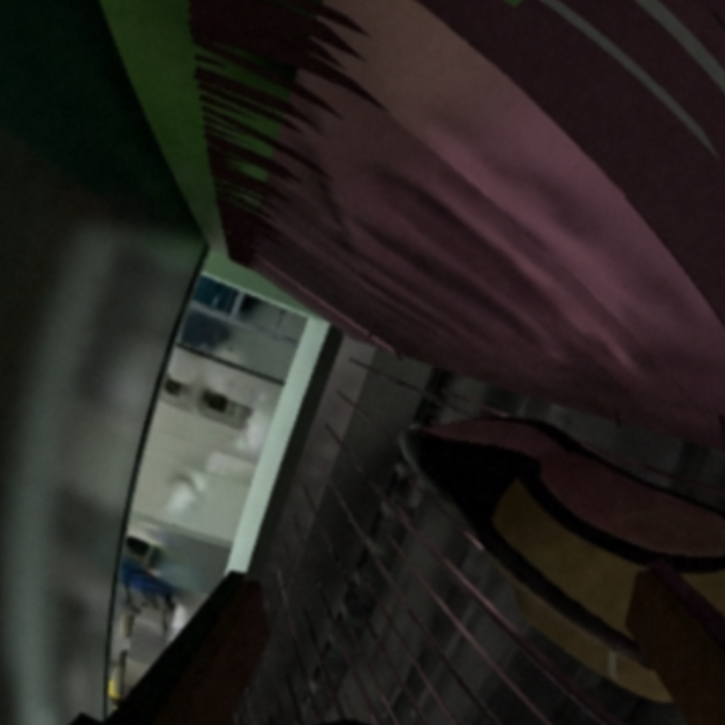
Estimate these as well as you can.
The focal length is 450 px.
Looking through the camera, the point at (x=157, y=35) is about 90 mm away.
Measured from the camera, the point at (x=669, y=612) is 58 mm away.
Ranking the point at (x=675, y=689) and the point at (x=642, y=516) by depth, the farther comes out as the point at (x=642, y=516).
